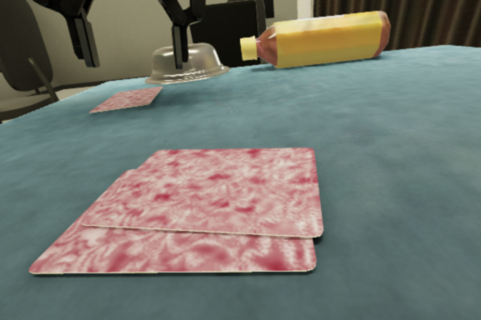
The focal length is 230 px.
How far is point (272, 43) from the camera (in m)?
0.318
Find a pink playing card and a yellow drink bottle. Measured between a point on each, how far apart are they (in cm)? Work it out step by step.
Pink playing card: at (254, 187), depth ≈ 9.2 cm
Yellow drink bottle: at (294, 45), depth ≈ 31.6 cm
Gap across the image ≈ 17.1 cm
Depth gap = 31.6 − 9.2 = 22.4 cm
Distance = √(gap across the image² + depth gap²) = √(17.1² + 22.4²) = 28.2 cm
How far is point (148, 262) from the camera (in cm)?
6.8
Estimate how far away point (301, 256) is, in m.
0.065
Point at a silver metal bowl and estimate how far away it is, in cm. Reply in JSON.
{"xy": [200, 56], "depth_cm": 33.1}
